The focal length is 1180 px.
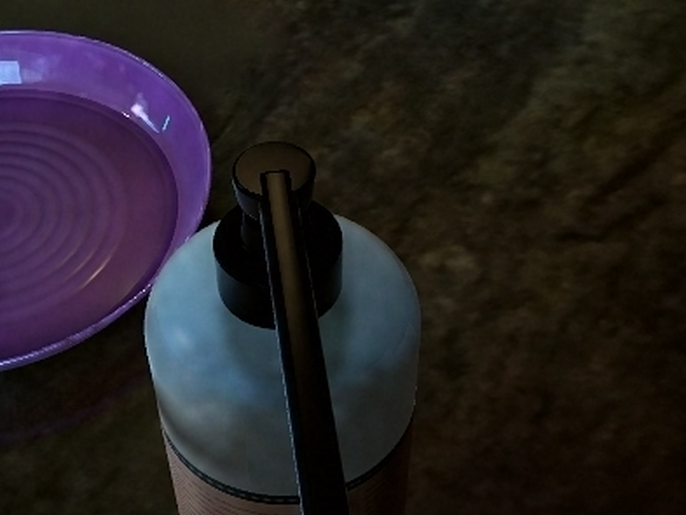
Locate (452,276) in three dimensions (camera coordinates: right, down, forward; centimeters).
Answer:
(4.1, 0.7, 44.3)

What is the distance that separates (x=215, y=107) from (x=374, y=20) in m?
0.090

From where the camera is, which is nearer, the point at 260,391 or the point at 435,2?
the point at 260,391

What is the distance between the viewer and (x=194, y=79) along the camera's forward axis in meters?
0.518

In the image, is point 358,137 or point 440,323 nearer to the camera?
point 440,323

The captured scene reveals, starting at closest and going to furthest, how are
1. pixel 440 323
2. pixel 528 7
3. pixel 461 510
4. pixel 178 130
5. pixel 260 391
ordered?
pixel 260 391
pixel 461 510
pixel 440 323
pixel 178 130
pixel 528 7

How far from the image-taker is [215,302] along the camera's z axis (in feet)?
0.883

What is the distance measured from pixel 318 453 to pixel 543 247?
10.49 inches

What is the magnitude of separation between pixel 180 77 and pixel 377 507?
0.271 metres

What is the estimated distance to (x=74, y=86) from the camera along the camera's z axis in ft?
1.661

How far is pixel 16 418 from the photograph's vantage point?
0.399 m

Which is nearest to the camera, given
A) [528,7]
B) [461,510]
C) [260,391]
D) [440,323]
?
[260,391]

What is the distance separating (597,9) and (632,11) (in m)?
0.015

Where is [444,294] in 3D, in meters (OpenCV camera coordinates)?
(0.037, 0.014, 0.437)

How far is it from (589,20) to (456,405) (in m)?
0.221

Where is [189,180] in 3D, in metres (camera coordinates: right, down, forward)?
(-0.060, -0.030, 0.463)

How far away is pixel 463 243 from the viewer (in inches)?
17.87

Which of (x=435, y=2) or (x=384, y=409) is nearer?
(x=384, y=409)

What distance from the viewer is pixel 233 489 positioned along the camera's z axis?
28.3cm

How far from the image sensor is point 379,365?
265mm

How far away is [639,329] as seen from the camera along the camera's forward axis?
42.7 centimetres

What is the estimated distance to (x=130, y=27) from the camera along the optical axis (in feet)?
1.782

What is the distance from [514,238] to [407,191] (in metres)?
0.047
